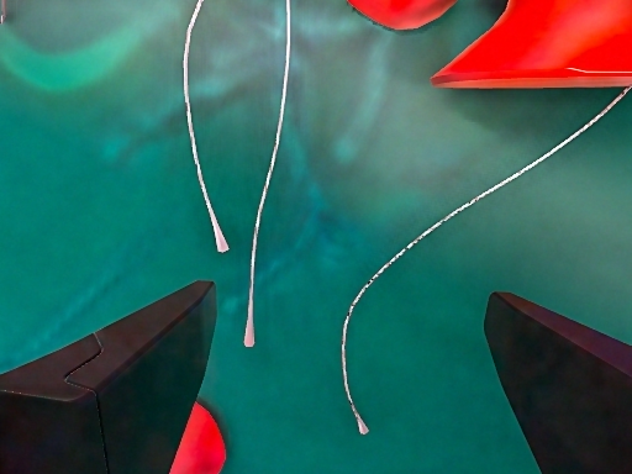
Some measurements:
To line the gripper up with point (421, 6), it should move 2.7 cm right and 7.0 cm up.
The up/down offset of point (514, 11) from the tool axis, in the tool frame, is 6.7 cm up.
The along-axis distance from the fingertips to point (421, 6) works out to 7.4 cm.
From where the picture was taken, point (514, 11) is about 13.4 cm away.
